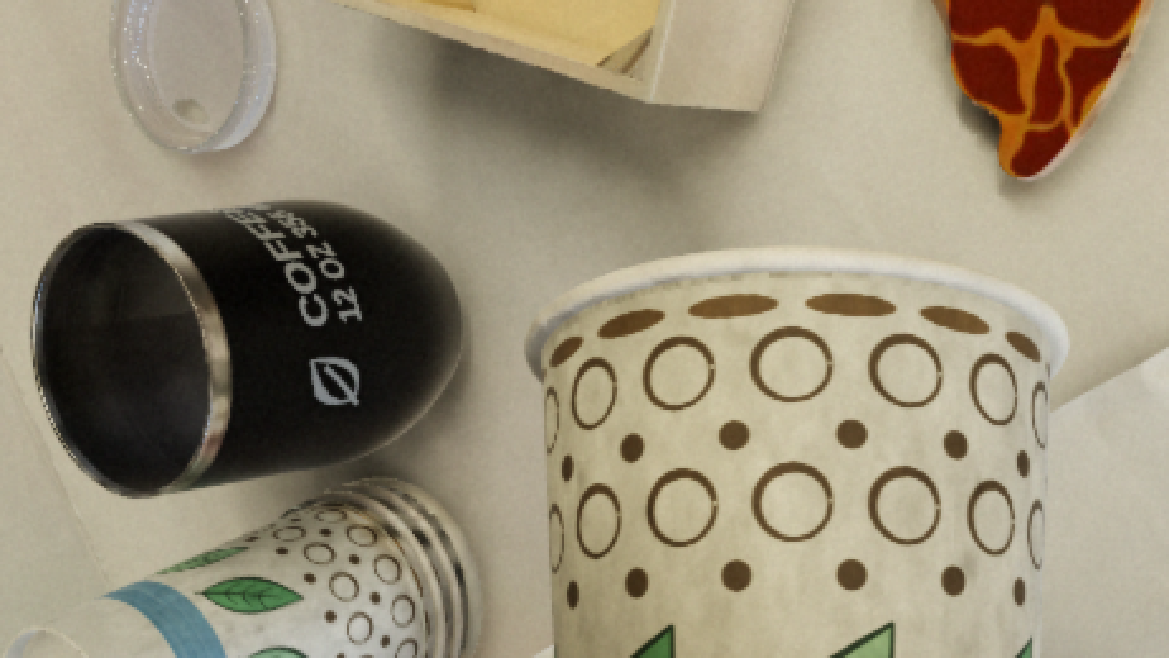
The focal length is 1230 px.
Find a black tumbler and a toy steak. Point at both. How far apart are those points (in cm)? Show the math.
Black tumbler: at (168, 408), depth ≈ 40.3 cm
Toy steak: at (1053, 6), depth ≈ 31.4 cm
Offset across the image ≈ 28.9 cm
Depth offset = 40.3 − 31.4 = 8.9 cm
Distance = √(offset across the image² + depth offset²) = √(28.9² + 8.9²) = 30.2 cm
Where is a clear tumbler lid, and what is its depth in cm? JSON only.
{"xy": [198, 26], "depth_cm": 47.3}
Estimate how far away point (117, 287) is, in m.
0.387
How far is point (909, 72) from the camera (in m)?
0.349
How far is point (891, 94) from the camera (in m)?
0.352
